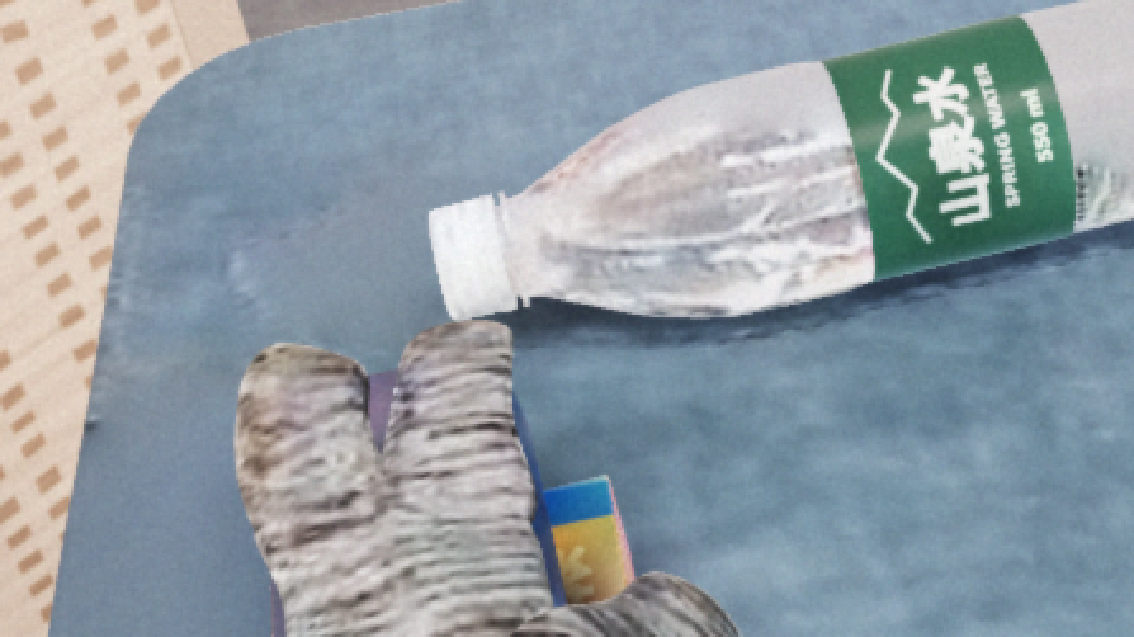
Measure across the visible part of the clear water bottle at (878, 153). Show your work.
True size ~ 6.2 cm
Endpoints: (854, 53), (907, 273)
Size in pixels = sqrt((907 - 854)**2 + (273 - 53)**2) = 226 px
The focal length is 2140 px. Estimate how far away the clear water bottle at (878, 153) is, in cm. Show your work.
Distance from the camera = focal length * true size / size in pixels = 2140 * 6.2 / 226 = 58.7 cm
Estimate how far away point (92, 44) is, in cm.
100.1
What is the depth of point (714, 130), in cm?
57.0
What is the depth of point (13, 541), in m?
1.06
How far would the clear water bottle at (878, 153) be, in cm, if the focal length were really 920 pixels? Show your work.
Distance from the camera = focal length * true size / size in pixels = 920 * 6.2 / 226 = 25.2 cm
